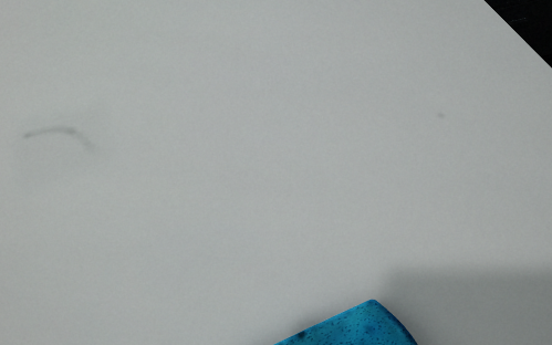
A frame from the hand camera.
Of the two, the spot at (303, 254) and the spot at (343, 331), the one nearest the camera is the spot at (343, 331).
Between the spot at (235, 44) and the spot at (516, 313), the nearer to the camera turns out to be the spot at (516, 313).
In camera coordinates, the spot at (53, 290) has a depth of 255 millimetres.
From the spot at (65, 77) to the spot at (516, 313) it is 284 millimetres.
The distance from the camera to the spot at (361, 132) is 301 millimetres.
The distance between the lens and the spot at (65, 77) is 341 millimetres.
